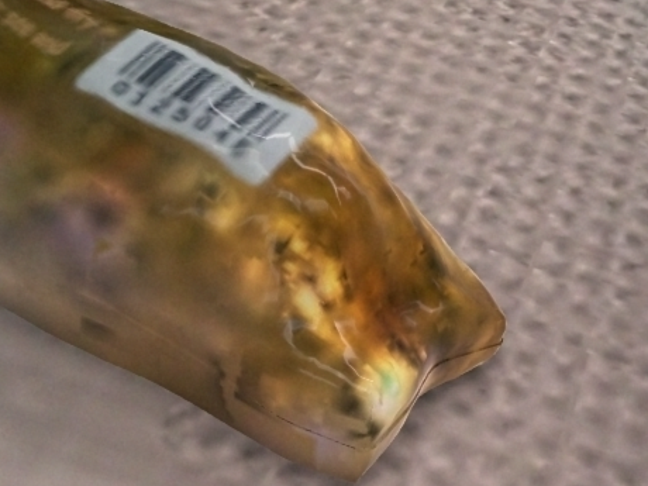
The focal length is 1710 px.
What's the distance from my viewpoint to the point at (361, 428)?
A) 486 millimetres B) 278 millimetres
B
Estimate the camera's range to the point at (306, 306).
A) 1253 millimetres B) 594 millimetres C) 282 millimetres D) 2643 millimetres
C
What distance separates the point at (266, 296) from the camera?
A) 282 millimetres B) 578 millimetres
A
depth from camera for the point at (357, 320)
A) 149 millimetres B) 1058 millimetres C) 551 millimetres D) 286 millimetres
D
Length of the straight line joining the shiny golden-brown packet near (28, 148) and the point at (266, 296)?
A) 25 millimetres B) 36 millimetres C) 51 millimetres
C
